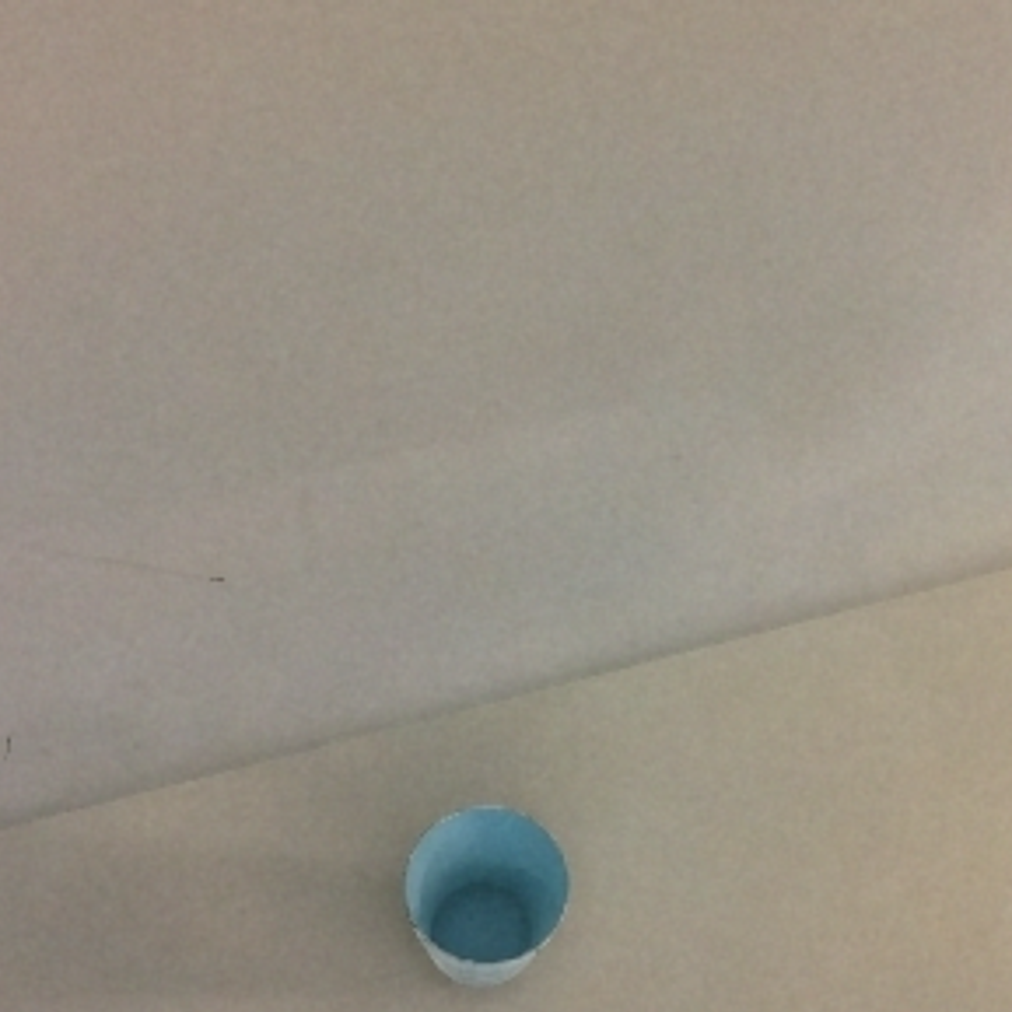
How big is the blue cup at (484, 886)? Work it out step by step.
Actual span ≈ 8.0 cm
Endpoints: (423, 948), (545, 826)
Span in pixels = sqrt((545 - 423)^2 + (948 - 826)^2) = 173 px
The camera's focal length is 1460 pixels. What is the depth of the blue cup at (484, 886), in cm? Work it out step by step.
Depth = focal length * actual span / span in pixels = 1460 * 8.0 / 173 = 67.5 cm
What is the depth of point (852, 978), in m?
0.745
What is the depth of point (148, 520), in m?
0.537
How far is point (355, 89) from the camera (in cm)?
38.9
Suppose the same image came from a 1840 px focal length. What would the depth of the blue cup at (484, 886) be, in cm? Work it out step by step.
Depth = focal length * actual span / span in pixels = 1840 * 8.0 / 173 = 85.1 cm
